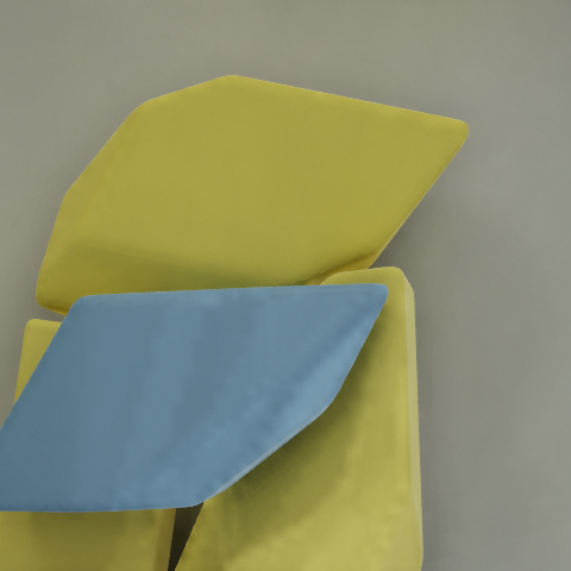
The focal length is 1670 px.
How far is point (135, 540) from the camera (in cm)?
49.5
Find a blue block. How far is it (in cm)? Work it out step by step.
Location: (91, 401)
Opposite edges: (175, 291), (185, 506)
Span in the image = √((185 - 175)² + (506 - 291)²) = 215 px
True span ≈ 5.7 cm
Depth = focal length × true span / span in the image = 1670 × 5.7 / 215 = 44.3 cm
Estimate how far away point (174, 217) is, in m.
0.499
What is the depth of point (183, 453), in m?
0.438
